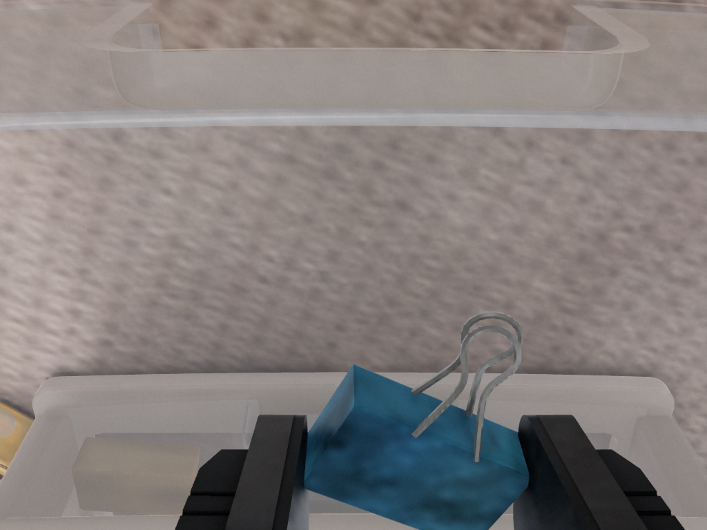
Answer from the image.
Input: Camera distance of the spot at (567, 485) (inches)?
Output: 3 inches
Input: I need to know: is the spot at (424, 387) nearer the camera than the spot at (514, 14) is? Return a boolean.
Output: true
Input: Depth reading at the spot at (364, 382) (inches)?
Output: 4 inches
